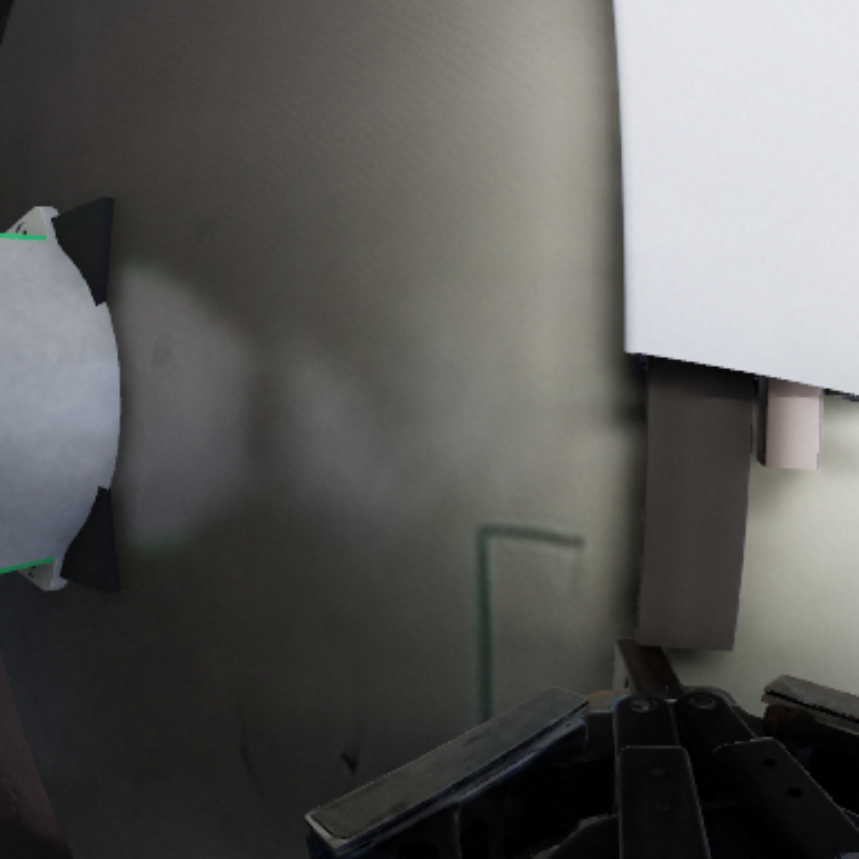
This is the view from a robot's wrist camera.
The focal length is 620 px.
[request] Sideways move to line up with the spot at x=285, y=81, please.
[reply] 11.3 cm left
[request] gap between jaw tips and the spot at x=187, y=41?
[reply] 28.8 cm
[request] How far does the hand need to go straight ahead to be even with the spot at x=285, y=81?
[reply] 3.7 cm
[request] How far vertically does the spot at x=285, y=81 sit from the gripper's forward line, in the gripper's own frame?
[reply] 18.9 cm up
